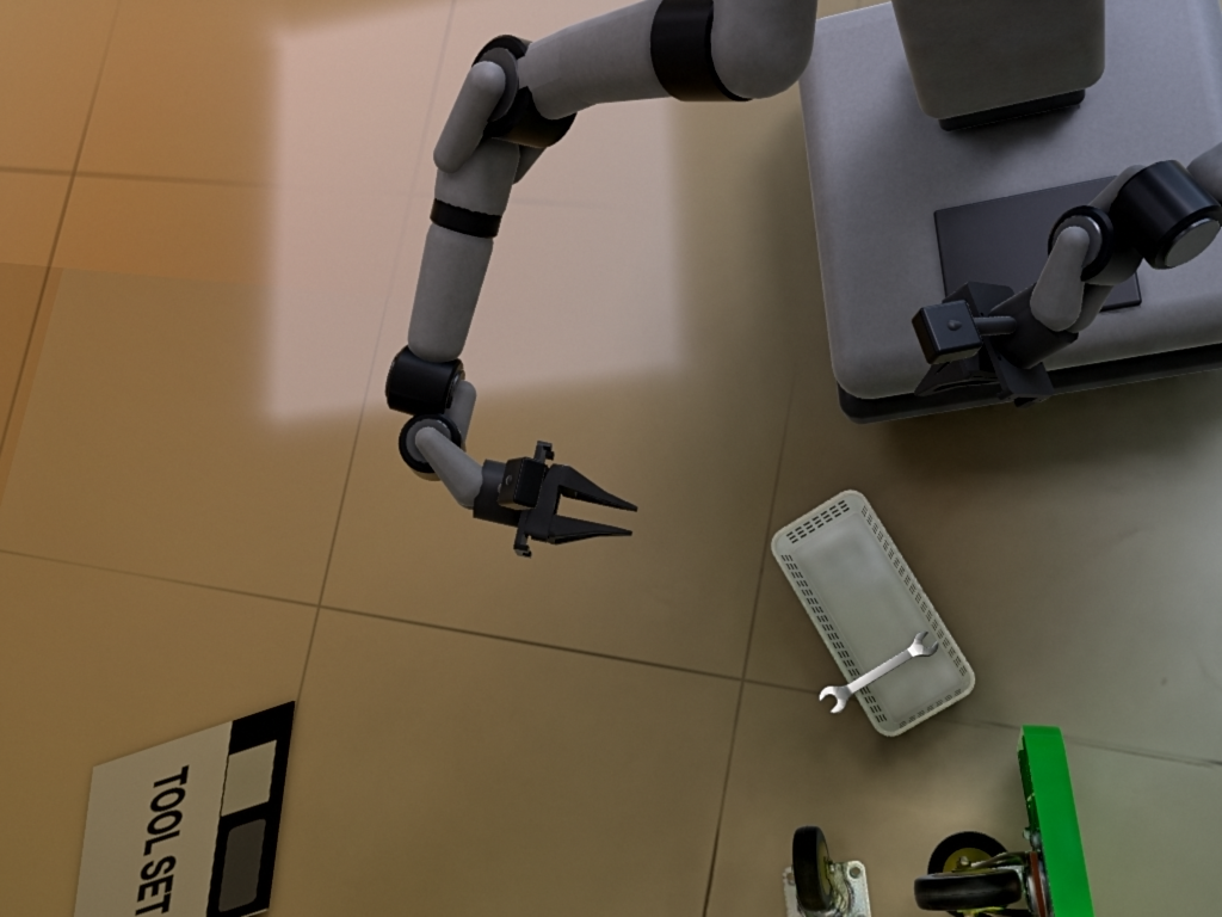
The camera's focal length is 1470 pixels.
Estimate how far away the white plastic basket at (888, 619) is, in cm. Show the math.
Actual size ≈ 12.9 cm
Opposite edges: (823, 641), (919, 585)
Size in the image = √((919 - 823)² + (641 - 585)²) = 111 px
Depth = focal length × actual size / size in the image = 1470 × 12.9 / 111 = 170.8 cm
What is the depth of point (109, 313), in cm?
222.7
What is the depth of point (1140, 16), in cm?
162.2
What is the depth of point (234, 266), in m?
2.173
